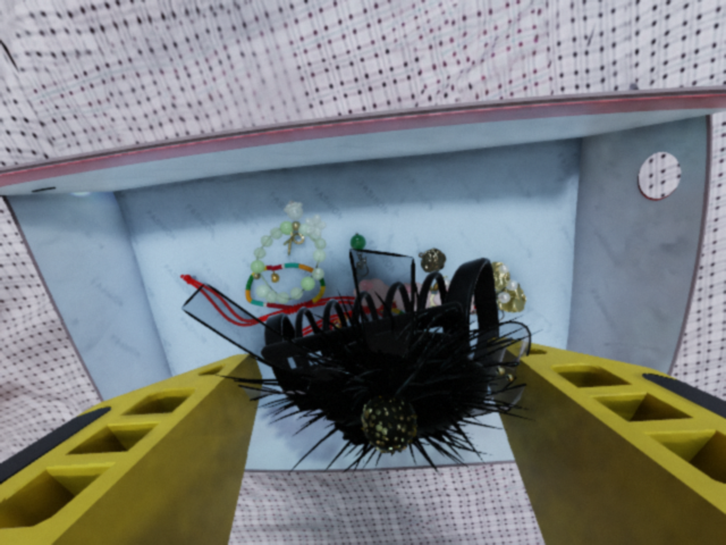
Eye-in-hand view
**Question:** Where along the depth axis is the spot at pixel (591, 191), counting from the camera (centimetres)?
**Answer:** 15.2

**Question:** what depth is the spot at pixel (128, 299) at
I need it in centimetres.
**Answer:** 18.2

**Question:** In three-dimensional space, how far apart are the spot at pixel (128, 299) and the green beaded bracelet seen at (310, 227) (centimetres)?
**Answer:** 12.5

